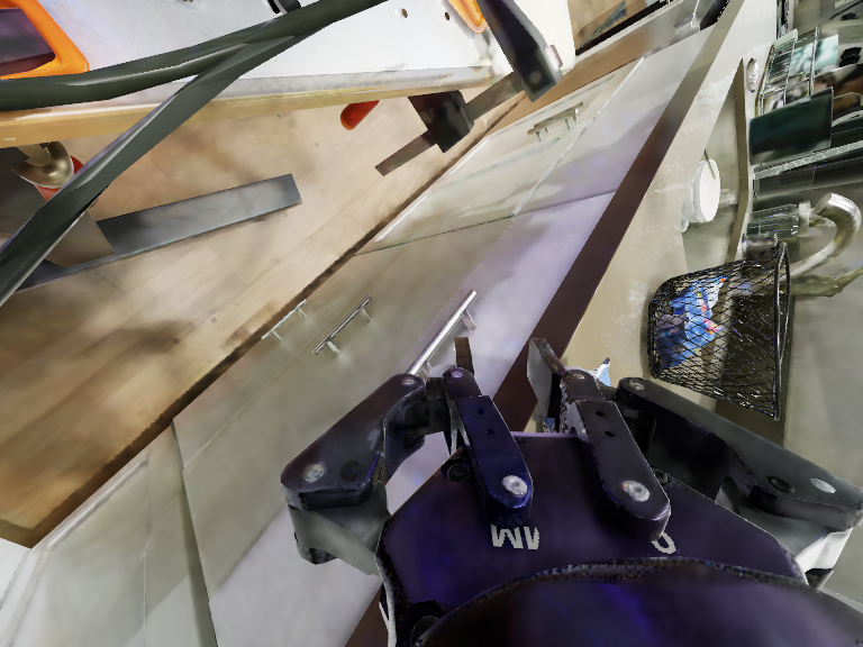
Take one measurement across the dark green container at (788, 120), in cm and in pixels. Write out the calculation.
True size ≈ 13.7 cm
Edge pixels: (786, 104), (798, 154)
Apparent size = √((798 - 786)² + (154 - 104)²) = 51 px
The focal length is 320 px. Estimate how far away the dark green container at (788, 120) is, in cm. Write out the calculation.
Distance = focal length · true size / apparent size = 320 · 13.7 / 51 = 86.0 cm
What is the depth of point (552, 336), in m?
0.28
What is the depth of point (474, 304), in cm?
40.5
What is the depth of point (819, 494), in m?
0.07
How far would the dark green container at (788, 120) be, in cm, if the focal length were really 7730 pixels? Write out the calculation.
Distance = focal length · true size / apparent size = 7730 · 13.7 / 51 = 2076.5 cm
